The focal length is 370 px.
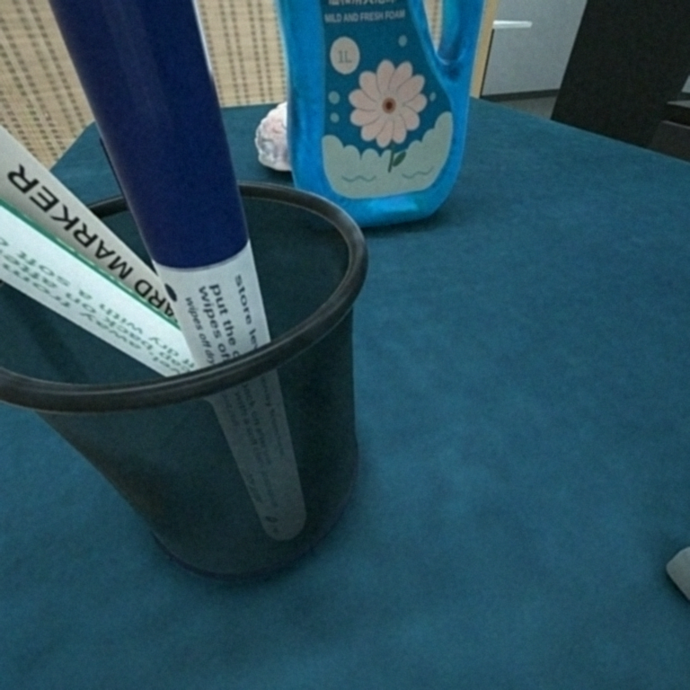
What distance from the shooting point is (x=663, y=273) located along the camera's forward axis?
254mm

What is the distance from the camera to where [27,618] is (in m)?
0.12

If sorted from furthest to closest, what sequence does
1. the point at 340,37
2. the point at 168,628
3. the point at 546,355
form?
1. the point at 340,37
2. the point at 546,355
3. the point at 168,628

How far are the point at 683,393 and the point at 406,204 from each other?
21.4 centimetres

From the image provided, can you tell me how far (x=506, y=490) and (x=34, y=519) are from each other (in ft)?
0.59

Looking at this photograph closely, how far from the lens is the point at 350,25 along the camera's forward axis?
217 mm

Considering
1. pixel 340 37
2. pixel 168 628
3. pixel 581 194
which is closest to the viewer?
pixel 168 628

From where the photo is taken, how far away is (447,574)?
4.83 inches

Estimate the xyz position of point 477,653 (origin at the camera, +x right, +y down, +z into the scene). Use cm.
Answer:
(3.9, 9.0, 10.8)

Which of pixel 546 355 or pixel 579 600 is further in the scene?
pixel 546 355

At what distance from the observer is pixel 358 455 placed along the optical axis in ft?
0.49

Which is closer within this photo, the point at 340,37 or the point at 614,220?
the point at 340,37

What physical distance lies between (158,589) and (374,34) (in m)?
0.30

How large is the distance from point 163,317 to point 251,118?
2.164ft

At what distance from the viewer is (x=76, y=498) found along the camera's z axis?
5.67 inches

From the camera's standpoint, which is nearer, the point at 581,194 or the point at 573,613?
the point at 573,613

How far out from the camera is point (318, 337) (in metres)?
0.07

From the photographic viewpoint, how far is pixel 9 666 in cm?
10.7

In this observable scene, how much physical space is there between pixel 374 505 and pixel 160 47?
0.460ft

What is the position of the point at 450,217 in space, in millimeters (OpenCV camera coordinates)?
(93, -112, 325)

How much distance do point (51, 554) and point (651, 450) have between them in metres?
0.23

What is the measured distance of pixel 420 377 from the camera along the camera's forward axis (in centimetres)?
18.7

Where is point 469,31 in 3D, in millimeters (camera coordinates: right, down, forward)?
(81, -205, 241)
